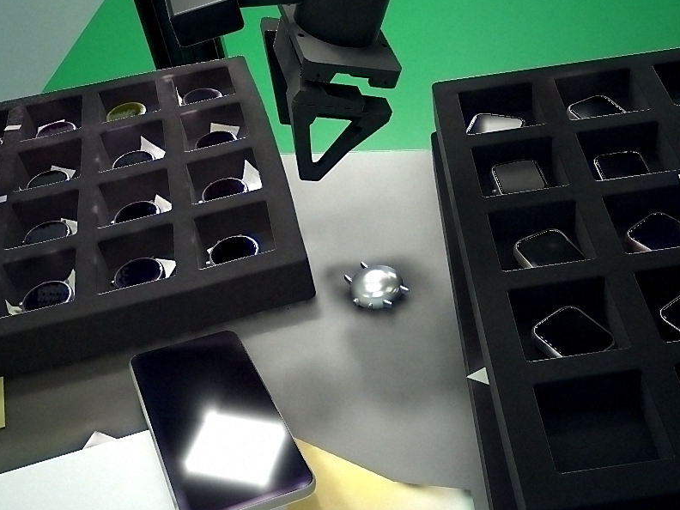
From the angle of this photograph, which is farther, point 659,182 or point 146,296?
point 146,296

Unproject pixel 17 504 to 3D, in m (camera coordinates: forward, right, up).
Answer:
(0.547, -0.199, -0.154)

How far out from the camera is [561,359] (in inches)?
19.89

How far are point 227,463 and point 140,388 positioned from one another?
95 mm

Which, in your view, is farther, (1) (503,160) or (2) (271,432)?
(1) (503,160)

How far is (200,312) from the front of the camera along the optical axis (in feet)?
2.156

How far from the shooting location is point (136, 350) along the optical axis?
0.662 metres

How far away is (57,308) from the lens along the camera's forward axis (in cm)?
64.7

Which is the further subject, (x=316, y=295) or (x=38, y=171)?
(x=38, y=171)

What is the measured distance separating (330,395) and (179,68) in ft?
1.395

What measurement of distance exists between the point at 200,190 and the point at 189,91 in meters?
0.157

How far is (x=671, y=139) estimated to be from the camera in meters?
0.634

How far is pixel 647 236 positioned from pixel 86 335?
0.399 meters

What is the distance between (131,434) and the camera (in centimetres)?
60.5

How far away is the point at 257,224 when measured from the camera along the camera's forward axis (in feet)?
2.361

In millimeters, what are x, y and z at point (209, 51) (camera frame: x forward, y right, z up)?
(1271, -185, 289)

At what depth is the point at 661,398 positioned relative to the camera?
47.6cm
